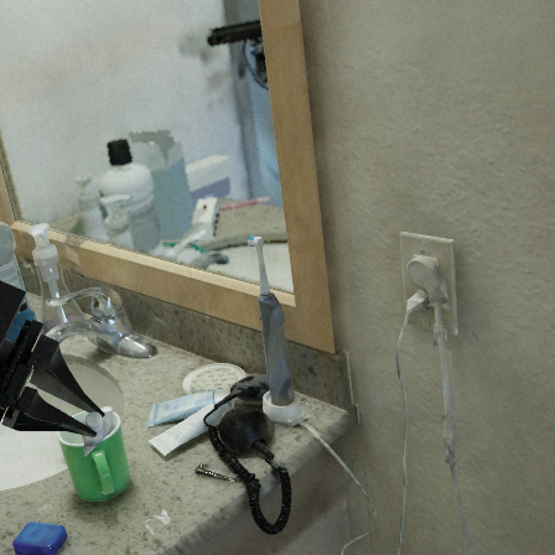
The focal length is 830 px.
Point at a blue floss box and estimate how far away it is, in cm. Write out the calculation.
Location: (36, 546)
Edges: (16, 537), (64, 542)
Span in pixels = sqrt((64 - 16)^2 + (542 - 537)^2) = 48 px
Actual span: about 5.4 cm
Depth = focal length * actual span / span in pixels = 830 * 5.4 / 48 = 93.4 cm
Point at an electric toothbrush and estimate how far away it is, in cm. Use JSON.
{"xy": [285, 387], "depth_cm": 106.3}
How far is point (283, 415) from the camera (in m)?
1.067
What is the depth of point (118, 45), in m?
1.149
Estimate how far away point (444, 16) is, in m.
0.788
